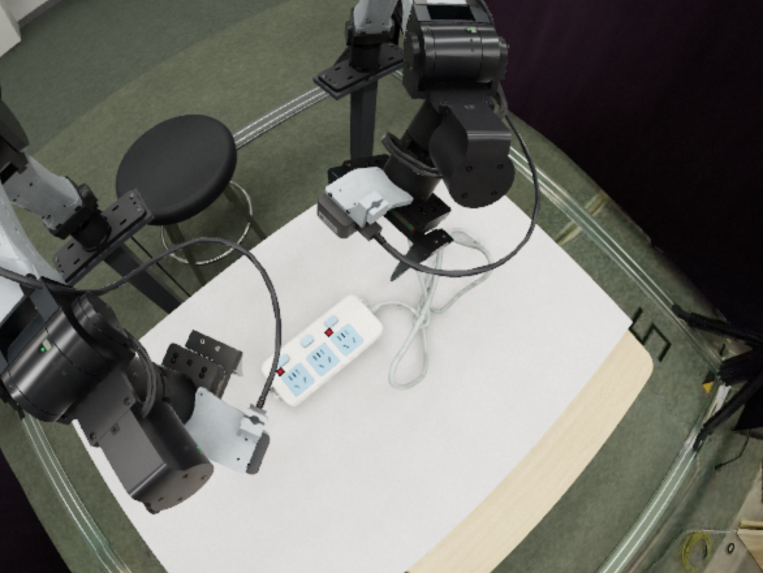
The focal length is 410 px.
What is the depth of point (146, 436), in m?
0.21
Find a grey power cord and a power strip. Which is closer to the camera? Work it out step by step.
Grey power cord: at (419, 322), depth ≈ 45.1 cm
Power strip: at (340, 336), depth ≈ 53.9 cm
Comparison: 45.1 < 53.9
Answer: grey power cord
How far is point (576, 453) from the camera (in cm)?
54.9
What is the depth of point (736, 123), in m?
0.86
